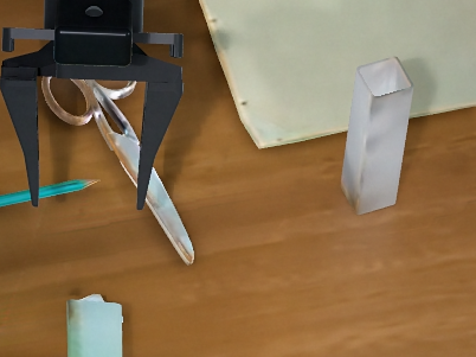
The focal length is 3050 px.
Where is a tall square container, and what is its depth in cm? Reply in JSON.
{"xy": [383, 101], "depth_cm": 179.7}
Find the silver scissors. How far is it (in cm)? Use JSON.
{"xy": [121, 147], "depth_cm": 188.4}
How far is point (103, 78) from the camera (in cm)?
171.8
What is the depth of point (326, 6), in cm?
197.6
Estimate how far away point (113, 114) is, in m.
1.903
